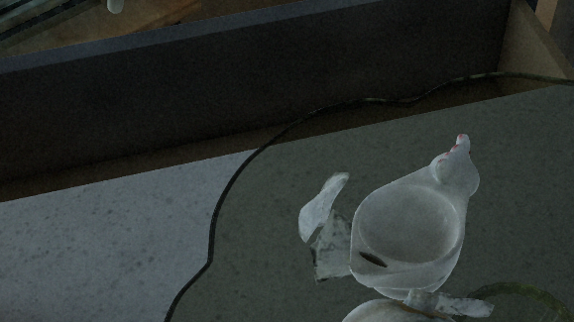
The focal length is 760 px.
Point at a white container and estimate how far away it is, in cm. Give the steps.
Position in the image: (387, 228)
Opposite edges: (364, 199), (464, 226)
Size in pixels = √((464 − 364)² + (226 − 199)²) = 104 px
Real size ≈ 4.5 cm
Depth = focal length × real size / size in pixels = 760 × 4.5 / 104 = 32.9 cm
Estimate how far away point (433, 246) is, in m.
0.339
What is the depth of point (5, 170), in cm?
78.3
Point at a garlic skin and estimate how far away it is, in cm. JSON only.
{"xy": [336, 248], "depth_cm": 35.7}
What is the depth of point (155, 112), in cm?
77.1
